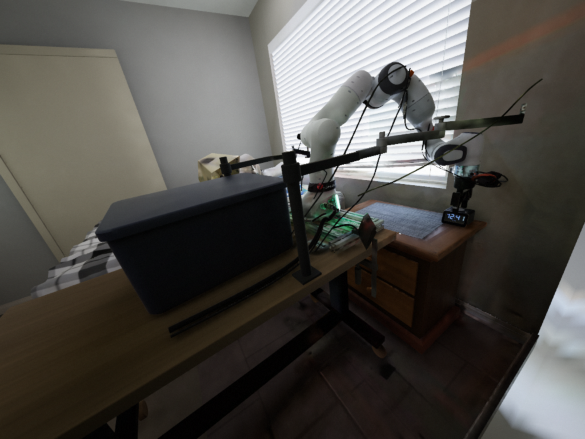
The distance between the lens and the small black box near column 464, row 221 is 92.5 cm.
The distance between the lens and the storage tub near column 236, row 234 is 60.7 cm.
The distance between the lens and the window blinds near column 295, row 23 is 172.6 cm.
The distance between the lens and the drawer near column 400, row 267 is 97.6 cm.
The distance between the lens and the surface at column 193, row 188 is 73.2 cm.
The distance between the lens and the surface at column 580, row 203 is 75.7 cm.
